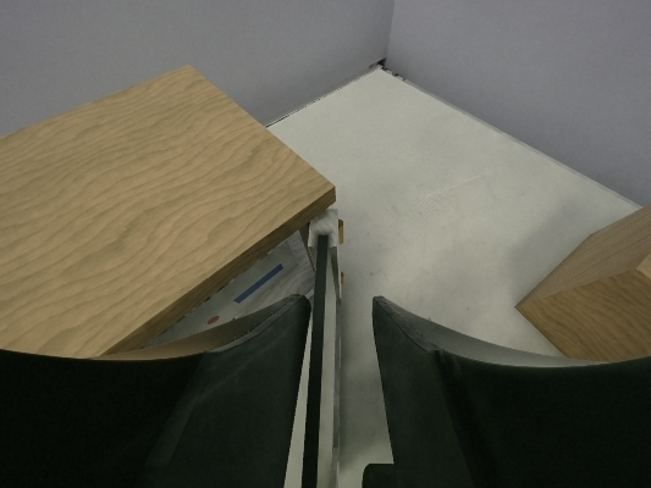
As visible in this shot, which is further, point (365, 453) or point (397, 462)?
point (365, 453)

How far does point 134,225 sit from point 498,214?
0.348 m

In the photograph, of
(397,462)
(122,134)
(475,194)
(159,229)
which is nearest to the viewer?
(397,462)

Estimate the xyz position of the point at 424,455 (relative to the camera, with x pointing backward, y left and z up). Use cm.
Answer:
(-4.4, -2.0, -4.3)

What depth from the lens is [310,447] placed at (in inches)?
3.01

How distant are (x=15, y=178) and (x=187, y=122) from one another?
81 mm

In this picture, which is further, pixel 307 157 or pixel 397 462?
pixel 307 157

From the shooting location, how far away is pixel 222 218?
0.337ft

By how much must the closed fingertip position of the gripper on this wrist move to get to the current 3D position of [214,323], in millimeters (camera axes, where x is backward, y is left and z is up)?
(-99, 102, -46)

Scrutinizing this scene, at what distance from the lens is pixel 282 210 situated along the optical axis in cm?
10.2

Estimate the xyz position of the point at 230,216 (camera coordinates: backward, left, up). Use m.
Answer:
(-0.103, 0.040, 0.012)

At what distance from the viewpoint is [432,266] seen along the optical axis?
24.8 cm

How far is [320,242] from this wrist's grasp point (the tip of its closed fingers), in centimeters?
2.6

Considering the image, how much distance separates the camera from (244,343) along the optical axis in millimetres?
48

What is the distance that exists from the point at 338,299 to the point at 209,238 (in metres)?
0.132

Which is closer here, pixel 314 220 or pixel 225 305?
pixel 314 220

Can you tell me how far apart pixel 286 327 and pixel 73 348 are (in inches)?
2.77

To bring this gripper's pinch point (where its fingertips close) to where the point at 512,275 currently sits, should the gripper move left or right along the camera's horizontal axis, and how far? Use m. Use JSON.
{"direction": "right", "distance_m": 0.203}

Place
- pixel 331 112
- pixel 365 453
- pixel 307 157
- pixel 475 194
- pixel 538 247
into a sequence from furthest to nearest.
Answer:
pixel 331 112 → pixel 307 157 → pixel 475 194 → pixel 538 247 → pixel 365 453

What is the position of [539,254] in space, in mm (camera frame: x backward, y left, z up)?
(-243, -252, -12)

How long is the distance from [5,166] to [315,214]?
0.510ft

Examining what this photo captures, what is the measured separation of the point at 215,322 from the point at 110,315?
0.130m

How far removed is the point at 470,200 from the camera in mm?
284

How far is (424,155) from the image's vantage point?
32.7 cm

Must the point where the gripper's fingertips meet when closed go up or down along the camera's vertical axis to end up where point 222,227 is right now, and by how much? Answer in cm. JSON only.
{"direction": "up", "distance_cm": 3.1}

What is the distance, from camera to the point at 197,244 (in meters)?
0.098

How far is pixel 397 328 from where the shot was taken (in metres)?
0.062
